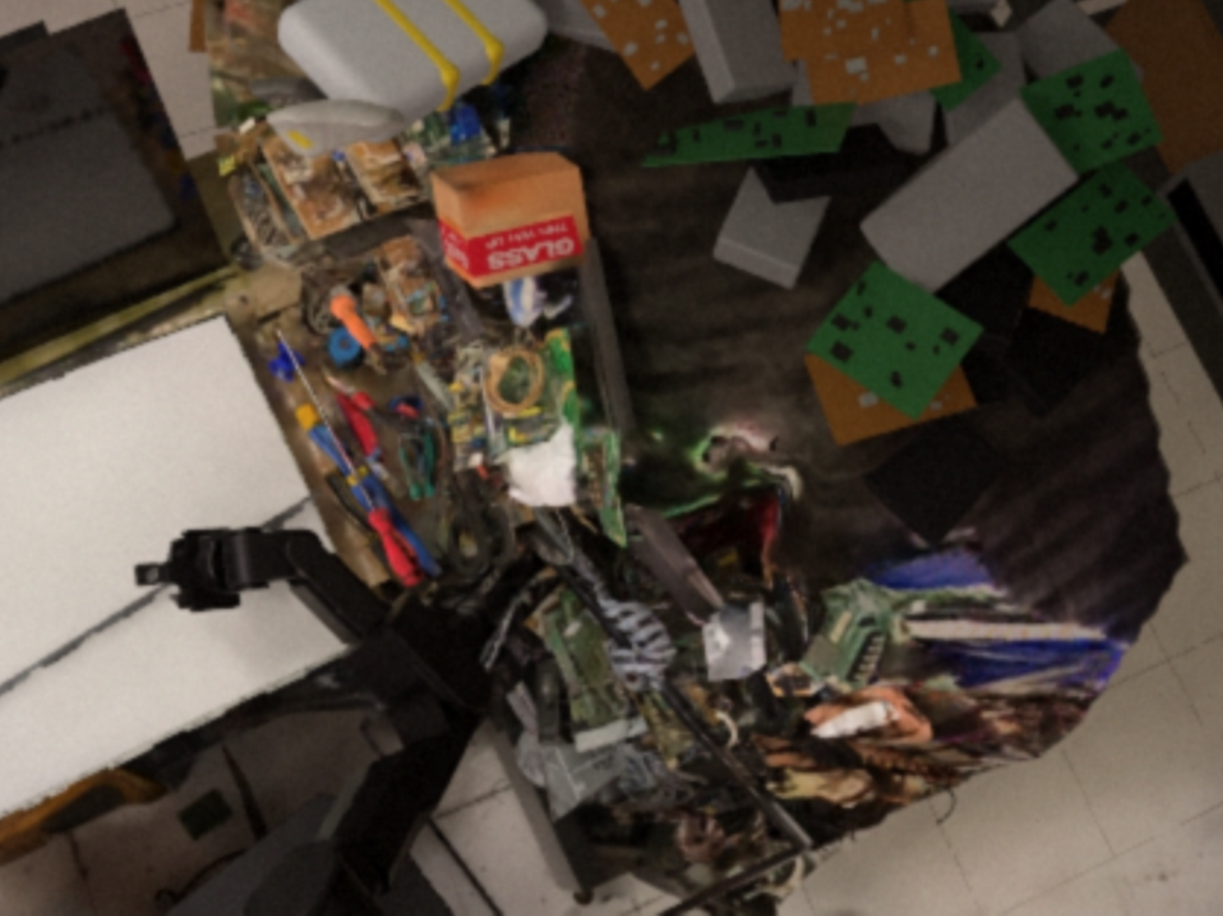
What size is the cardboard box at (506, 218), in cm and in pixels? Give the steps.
True size ≈ 18.9 cm
Edge pixels: (442, 231), (584, 204)
Apparent size = sqrt((584 - 442)^2 + (231 - 204)^2) = 145 px
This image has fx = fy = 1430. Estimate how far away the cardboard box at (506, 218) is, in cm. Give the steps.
Depth = focal length * true size / apparent size = 1430 * 18.9 / 145 = 186.4 cm
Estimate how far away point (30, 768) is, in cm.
182.4
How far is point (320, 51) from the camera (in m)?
1.73
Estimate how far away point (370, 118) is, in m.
1.69
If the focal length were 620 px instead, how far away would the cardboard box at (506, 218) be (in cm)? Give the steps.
Depth = focal length * true size / apparent size = 620 * 18.9 / 145 = 80.8 cm
